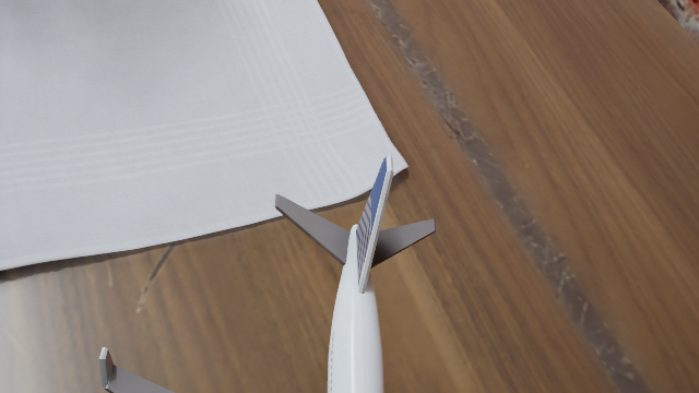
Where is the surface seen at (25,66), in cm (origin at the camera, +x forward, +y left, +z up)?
(34.0, 17.2, 6.9)

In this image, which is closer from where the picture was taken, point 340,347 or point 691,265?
point 340,347

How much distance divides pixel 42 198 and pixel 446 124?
230 millimetres

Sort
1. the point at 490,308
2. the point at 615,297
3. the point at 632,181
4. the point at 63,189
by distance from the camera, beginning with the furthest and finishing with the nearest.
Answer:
the point at 632,181, the point at 615,297, the point at 490,308, the point at 63,189

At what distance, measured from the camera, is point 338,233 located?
195mm

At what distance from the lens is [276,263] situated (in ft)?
1.015

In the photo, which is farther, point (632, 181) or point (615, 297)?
point (632, 181)

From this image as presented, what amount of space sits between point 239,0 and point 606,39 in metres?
0.283

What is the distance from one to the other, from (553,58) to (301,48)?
0.620 feet

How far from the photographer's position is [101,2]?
0.386 meters

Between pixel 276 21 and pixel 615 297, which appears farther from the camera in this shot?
pixel 276 21

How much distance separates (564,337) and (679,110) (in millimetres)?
235

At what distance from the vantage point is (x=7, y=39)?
13.80 inches

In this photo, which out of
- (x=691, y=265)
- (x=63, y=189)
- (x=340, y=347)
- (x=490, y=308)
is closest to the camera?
(x=340, y=347)

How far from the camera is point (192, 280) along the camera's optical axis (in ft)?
0.963

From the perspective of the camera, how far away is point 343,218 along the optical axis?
335 mm

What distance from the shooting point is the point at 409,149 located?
14.83 inches

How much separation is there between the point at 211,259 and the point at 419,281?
103 mm

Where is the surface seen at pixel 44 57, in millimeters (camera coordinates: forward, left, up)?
(347, 165, 75)

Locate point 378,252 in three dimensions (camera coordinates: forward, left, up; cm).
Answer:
(19.4, -0.9, -1.7)

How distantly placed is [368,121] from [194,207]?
119 millimetres

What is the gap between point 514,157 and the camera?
394 mm

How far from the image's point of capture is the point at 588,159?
40.9cm
